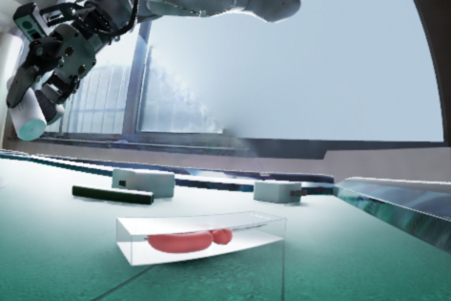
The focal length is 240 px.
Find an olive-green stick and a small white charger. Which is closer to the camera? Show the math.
Olive-green stick: pixel (147, 200), depth ≈ 20.7 cm
Small white charger: pixel (294, 193), depth ≈ 27.3 cm
Comparison: 20.7 < 27.3
Closer: olive-green stick
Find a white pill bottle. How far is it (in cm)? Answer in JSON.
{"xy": [26, 123], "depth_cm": 20.4}
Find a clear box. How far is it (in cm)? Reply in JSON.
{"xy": [174, 240], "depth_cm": 8.8}
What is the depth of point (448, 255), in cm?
6.1
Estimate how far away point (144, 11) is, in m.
0.31
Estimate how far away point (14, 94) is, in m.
0.20
